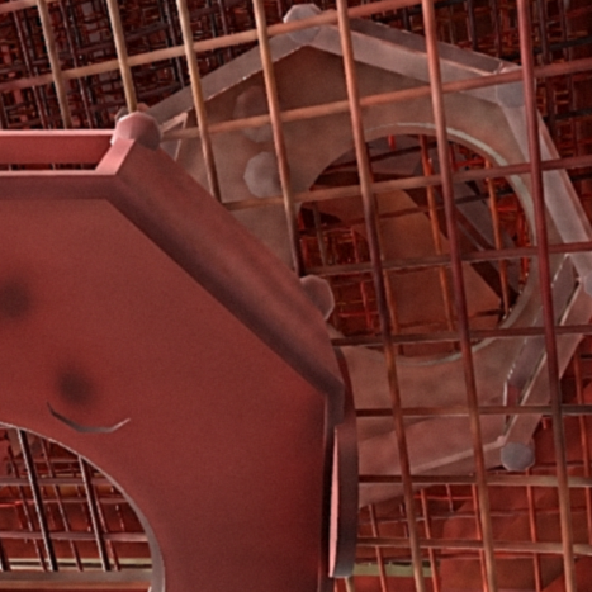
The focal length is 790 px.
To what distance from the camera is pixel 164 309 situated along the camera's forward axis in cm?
11.7

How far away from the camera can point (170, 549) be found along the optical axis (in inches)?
5.38

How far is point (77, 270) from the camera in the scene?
11.4 centimetres

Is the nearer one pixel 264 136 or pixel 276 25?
pixel 276 25

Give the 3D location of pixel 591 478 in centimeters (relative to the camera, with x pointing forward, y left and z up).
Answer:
(16.0, -5.8, -3.6)

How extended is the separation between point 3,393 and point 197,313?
0.113ft

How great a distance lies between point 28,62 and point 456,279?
14.9 centimetres

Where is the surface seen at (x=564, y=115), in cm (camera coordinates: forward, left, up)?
(19.8, -6.6, 4.4)

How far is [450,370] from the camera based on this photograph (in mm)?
222

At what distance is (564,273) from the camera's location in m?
0.204

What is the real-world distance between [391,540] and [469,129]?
0.101 metres

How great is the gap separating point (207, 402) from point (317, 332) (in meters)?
0.024

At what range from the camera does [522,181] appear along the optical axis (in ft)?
0.658

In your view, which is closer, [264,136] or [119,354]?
[119,354]

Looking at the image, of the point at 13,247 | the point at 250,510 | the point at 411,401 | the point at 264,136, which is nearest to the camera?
the point at 13,247

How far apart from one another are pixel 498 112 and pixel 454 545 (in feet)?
0.340

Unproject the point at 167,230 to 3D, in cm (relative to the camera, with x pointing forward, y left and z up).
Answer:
(11.3, 1.9, 1.0)

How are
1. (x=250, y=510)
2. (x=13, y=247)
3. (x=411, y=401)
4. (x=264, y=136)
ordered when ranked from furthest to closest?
(x=411, y=401) > (x=264, y=136) > (x=250, y=510) > (x=13, y=247)

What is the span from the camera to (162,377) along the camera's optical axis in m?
0.121

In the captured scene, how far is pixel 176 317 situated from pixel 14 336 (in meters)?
0.025

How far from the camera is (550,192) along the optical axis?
16.6cm

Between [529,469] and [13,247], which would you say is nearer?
[13,247]

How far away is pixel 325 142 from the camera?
20.7 cm
